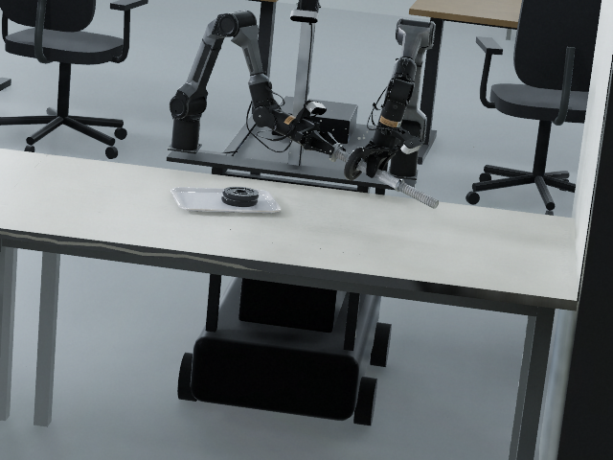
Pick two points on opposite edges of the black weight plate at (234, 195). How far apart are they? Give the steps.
True span: about 9.0 cm
Opposite edges: (223, 194), (258, 194)
Apparent span = 258 - 223 = 35 px
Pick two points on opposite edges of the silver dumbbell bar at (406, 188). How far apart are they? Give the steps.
True span: about 18.7 cm
Opposite edges: (375, 173), (438, 205)
Apparent span = sqrt((438 - 375)^2 + (205 - 173)^2) = 71 px
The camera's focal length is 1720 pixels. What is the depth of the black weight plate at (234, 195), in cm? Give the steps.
Depth = focal length * true span / apparent span = 1720 * 9.0 / 35 = 442.3 cm
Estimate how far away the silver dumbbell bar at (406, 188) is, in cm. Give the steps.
Depth = focal length * true span / apparent span = 1720 * 18.7 / 71 = 453.0 cm
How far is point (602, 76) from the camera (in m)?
4.074
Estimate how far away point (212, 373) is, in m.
4.888
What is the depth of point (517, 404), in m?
4.601
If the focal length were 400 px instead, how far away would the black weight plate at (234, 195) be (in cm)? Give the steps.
Depth = focal length * true span / apparent span = 400 * 9.0 / 35 = 102.9 cm
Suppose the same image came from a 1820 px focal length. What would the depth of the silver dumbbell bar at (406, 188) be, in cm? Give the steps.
Depth = focal length * true span / apparent span = 1820 * 18.7 / 71 = 479.4 cm
